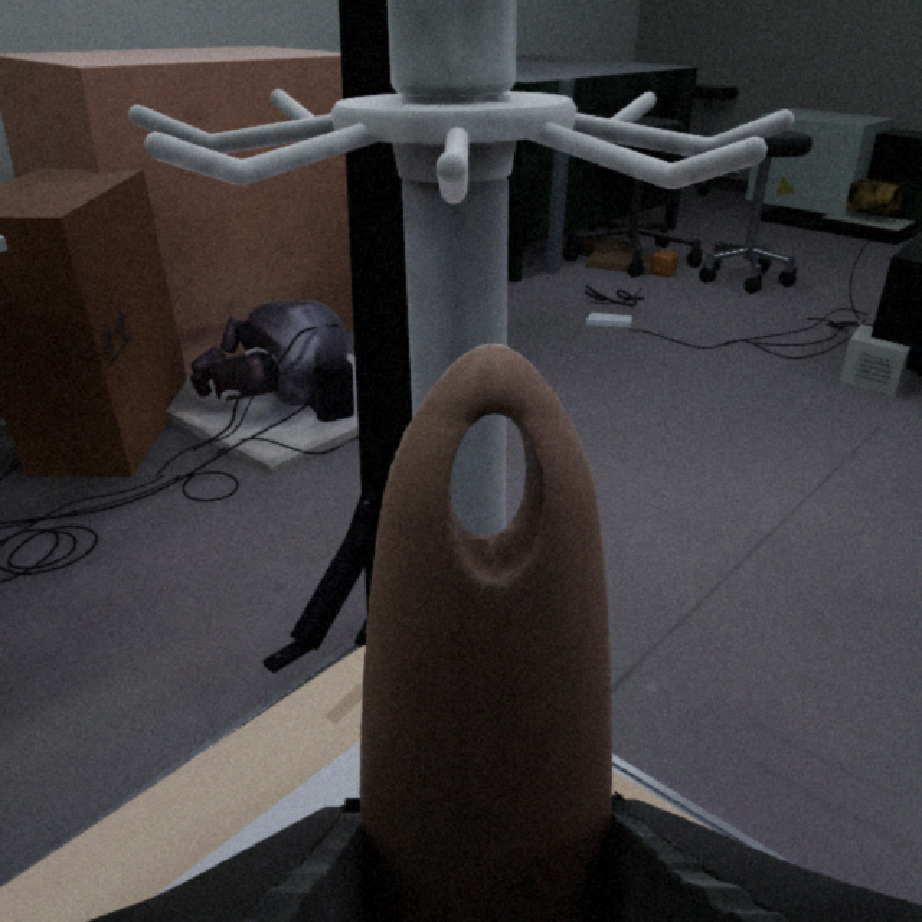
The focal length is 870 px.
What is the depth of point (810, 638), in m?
1.71
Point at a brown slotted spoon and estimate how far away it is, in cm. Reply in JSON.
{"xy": [464, 689], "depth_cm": 7.2}
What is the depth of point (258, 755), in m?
0.59
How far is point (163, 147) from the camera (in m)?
0.11
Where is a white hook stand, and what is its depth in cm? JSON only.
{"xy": [440, 85], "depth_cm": 13.7}
